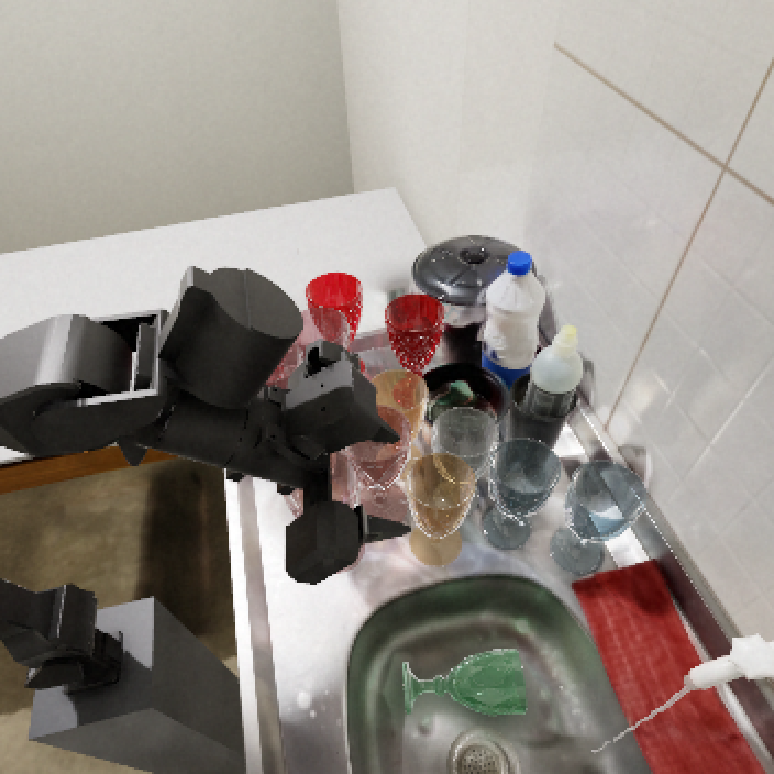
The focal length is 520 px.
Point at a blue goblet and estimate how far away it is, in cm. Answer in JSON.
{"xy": [524, 487], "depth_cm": 66.6}
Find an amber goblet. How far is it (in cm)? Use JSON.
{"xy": [440, 493], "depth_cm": 66.3}
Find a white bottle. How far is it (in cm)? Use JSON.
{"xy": [520, 300], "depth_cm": 67.2}
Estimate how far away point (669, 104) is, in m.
0.497
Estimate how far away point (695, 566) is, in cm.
61.2
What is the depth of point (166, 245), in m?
1.453
